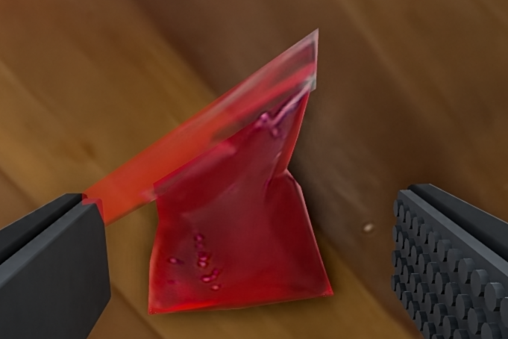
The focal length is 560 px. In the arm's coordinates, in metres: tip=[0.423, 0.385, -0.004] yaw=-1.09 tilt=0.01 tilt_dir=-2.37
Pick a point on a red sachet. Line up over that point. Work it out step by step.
Red sachet: at (226, 189)
Where the gripper would land: (248, 222)
Error right in the image ~ -0.004 m
Error up in the image ~ 0.009 m
Image right, in the arm's axes = (cos(yaw), sin(yaw)) = (cos(-1.09), sin(-1.09)) = (0.462, -0.887)
Image up, in the arm's axes = (-sin(yaw), cos(yaw)) = (0.887, 0.462)
Move = error right * image right + error up * image up = -0.004 * (0.462, -0.887) + 0.009 * (0.887, 0.462) = (0.006, 0.008) m
Target = tip + move = (0.423, 0.385) + (0.006, 0.008) = (0.429, 0.393) m
Length of the move = sqrt(0.006**2 + 0.008**2) = 0.010 m
Lined up to begin with (within 0.02 m)? 0.010 < 0.02, so yes
